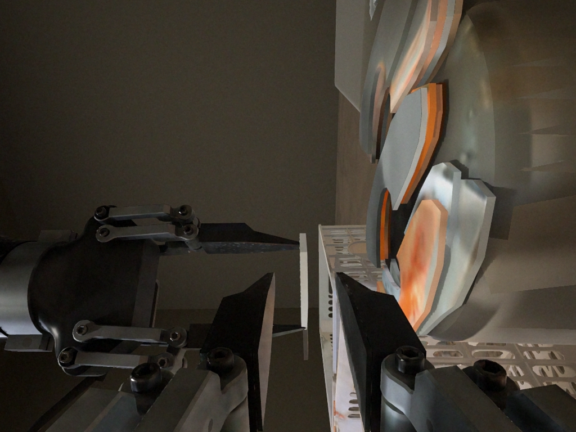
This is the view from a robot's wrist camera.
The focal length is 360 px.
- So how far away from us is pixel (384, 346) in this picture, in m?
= 0.078
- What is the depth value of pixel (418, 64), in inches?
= 6.7
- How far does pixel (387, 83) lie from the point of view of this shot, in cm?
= 21.9
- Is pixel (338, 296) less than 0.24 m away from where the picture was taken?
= yes
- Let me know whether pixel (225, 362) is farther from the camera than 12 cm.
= no
